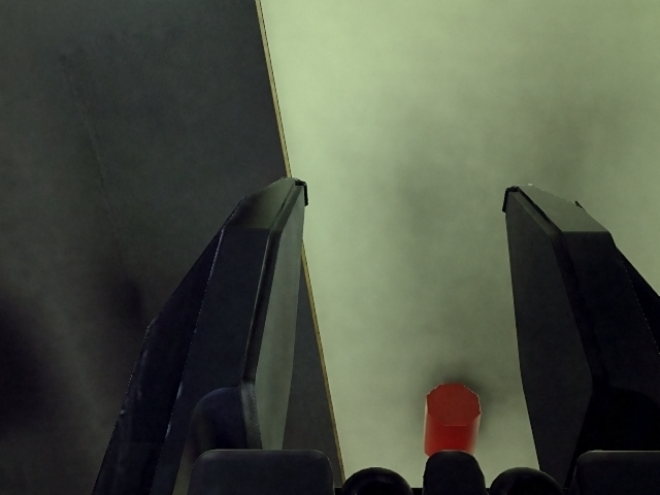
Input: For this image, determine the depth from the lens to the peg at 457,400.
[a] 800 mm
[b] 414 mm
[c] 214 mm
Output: c
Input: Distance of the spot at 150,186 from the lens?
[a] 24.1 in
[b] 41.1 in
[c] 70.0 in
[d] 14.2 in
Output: b
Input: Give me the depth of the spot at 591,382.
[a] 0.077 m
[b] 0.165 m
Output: a
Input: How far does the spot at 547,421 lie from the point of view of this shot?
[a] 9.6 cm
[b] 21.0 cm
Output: a
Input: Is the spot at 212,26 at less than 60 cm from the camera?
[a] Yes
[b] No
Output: b
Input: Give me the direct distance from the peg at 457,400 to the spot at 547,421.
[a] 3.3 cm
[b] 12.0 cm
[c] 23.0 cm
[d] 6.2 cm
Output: b
